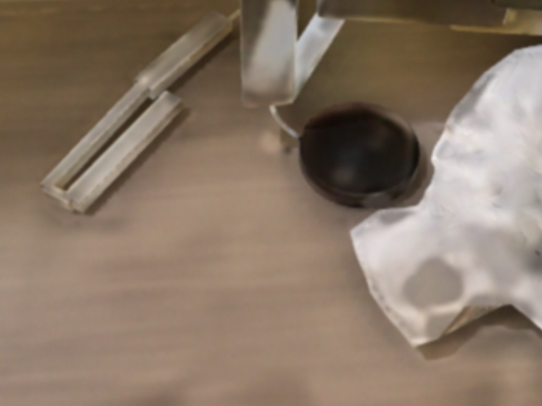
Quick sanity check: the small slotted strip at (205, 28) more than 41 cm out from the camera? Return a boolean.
false
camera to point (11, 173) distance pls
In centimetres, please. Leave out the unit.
18.5
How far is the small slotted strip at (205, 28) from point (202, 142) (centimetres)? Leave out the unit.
2.5
